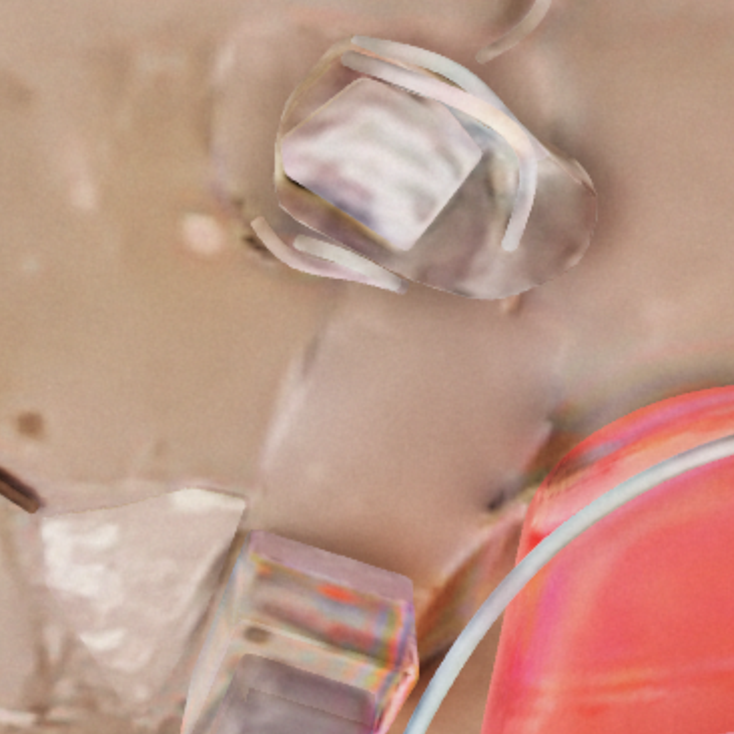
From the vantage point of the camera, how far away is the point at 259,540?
0.930 feet

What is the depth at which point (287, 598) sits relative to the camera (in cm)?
26.5

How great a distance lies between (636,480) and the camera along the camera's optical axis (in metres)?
0.21

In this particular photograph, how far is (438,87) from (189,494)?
0.14 m

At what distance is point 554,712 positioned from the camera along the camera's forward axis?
18.7 cm

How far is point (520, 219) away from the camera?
204 millimetres

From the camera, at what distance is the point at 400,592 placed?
11.35 inches

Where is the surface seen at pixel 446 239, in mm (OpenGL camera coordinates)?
(17, 28, -217)

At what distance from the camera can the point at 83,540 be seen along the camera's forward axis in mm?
291

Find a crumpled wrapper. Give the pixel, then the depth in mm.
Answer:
(163, 586), 302 mm

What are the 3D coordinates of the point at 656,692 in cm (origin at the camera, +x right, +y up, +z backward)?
(4.9, -5.5, -17.2)

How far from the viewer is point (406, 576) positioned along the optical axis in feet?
0.97
